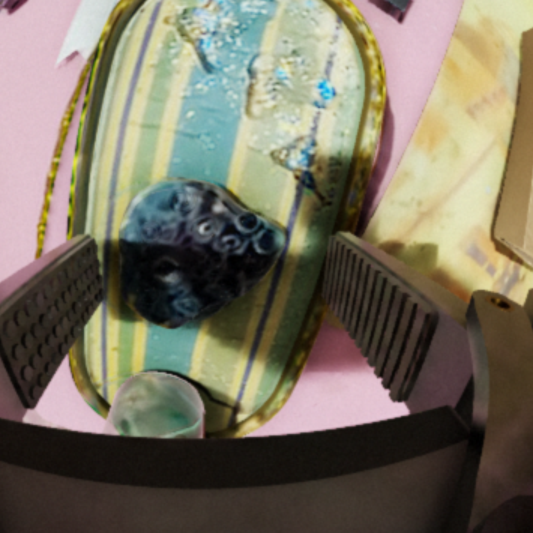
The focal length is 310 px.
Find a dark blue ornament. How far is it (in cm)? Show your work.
Location: (213, 242)
Edge pixels: (123, 214), (244, 294)
Apparent span = sqrt((244 - 123)**2 + (294 - 214)**2) = 145 px
True span ~ 5.2 cm
Depth = focal length * true span / apparent span = 310 * 5.2 / 145 = 11.1 cm
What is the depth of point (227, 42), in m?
0.088
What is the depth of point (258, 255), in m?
0.106
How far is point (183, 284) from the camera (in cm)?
10.9
